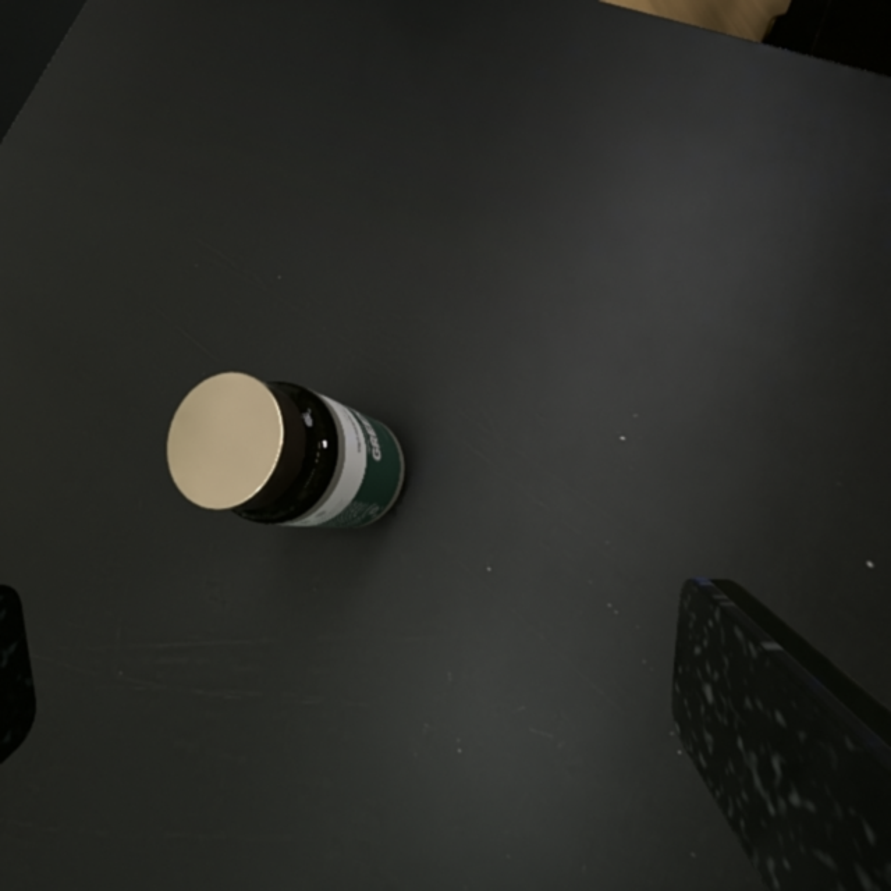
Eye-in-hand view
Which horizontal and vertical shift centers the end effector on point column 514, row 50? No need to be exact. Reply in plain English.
Just 5 centimeters to the right and 21 centimeters up.

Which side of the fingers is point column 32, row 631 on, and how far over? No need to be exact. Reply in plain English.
It's 27 centimeters to the left.

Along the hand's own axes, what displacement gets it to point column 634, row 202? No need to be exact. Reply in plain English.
11 centimeters to the right, 11 centimeters up and 24 centimeters forward, gripper frame.

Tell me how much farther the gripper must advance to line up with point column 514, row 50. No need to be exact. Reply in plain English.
Around 30 centimeters to go.

